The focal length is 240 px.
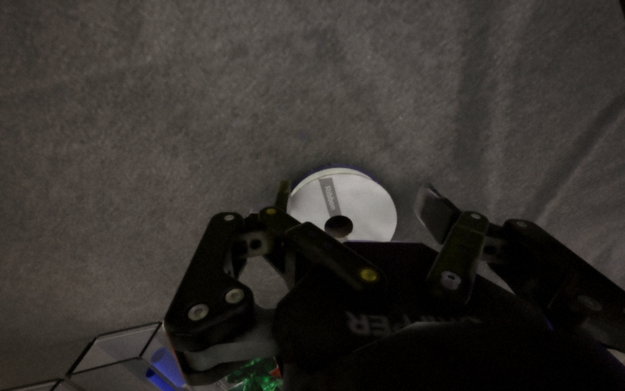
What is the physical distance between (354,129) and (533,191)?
15.2cm

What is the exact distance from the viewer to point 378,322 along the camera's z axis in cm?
6.5

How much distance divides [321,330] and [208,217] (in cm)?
14.8

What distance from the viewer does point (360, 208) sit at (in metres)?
0.162

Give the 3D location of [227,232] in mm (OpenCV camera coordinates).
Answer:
(-35, 15, 97)

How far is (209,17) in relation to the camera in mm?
125

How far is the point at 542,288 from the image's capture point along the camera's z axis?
9.6 centimetres

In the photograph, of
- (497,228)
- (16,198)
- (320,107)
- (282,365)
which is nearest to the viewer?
(282,365)

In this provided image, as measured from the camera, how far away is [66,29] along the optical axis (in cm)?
12.5

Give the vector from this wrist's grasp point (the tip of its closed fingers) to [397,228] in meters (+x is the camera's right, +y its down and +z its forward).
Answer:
(0.042, 0.033, 0.025)

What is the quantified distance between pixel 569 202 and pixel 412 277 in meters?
0.206

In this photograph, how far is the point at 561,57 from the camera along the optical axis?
0.141 meters

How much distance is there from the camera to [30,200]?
0.171m

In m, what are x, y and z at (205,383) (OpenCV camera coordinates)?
(-0.032, 0.056, 0.071)

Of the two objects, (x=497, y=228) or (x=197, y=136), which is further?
(x=197, y=136)

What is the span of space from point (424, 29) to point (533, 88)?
8.3 cm

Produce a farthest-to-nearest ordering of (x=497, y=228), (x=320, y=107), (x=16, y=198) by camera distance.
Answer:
(x=16, y=198), (x=320, y=107), (x=497, y=228)

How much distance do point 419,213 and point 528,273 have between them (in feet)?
0.200

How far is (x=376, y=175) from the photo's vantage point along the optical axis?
0.564 ft

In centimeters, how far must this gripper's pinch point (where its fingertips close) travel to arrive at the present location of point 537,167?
13.8

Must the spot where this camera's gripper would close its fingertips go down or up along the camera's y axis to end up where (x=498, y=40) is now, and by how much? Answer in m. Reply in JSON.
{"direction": "up", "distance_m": 0.082}

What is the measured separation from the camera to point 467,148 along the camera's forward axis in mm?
165

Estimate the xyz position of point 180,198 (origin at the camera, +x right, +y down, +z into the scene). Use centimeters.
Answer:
(-9.8, 0.2, 17.5)

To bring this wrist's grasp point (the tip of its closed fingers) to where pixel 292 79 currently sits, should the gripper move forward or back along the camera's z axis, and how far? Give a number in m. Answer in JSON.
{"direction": "back", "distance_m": 0.030}

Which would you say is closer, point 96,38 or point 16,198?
point 96,38

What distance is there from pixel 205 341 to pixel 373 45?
0.515ft
